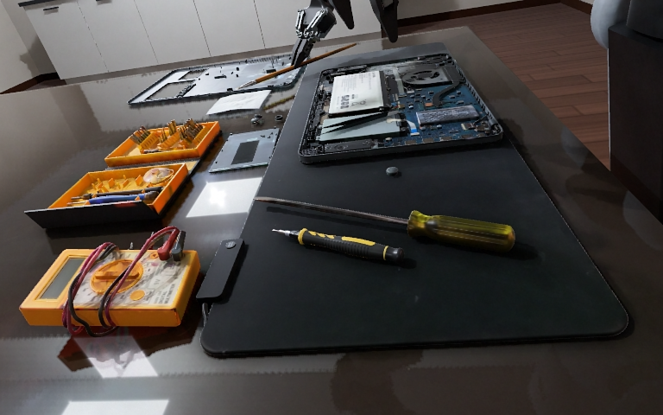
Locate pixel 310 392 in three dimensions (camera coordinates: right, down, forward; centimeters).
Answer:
(-1.4, 12.0, 26.6)

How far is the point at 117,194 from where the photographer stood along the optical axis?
1.694ft

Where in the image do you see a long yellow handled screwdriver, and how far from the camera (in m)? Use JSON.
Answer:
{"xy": [478, 231], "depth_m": 0.335}

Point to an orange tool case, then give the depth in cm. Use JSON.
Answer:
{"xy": [191, 150], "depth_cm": 58.8}

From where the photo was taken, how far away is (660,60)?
48.0 cm

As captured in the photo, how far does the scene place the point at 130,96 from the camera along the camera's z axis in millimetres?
964

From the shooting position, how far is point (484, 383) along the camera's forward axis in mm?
253

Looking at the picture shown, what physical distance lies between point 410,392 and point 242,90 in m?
0.720

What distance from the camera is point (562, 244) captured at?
0.334 m

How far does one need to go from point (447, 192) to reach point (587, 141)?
6.220ft

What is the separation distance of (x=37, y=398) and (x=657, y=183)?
2.387ft

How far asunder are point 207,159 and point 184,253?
0.255 m

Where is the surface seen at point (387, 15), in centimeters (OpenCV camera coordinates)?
(5.0, -17.1, 36.9)

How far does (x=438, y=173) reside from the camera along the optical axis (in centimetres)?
45.5

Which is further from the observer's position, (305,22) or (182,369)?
(305,22)

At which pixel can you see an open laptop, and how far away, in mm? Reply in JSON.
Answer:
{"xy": [438, 91], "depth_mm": 633}

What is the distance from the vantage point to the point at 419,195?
0.424 meters

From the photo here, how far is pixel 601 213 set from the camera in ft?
1.199

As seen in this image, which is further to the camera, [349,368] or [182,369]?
[182,369]

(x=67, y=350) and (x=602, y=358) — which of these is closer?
(x=602, y=358)
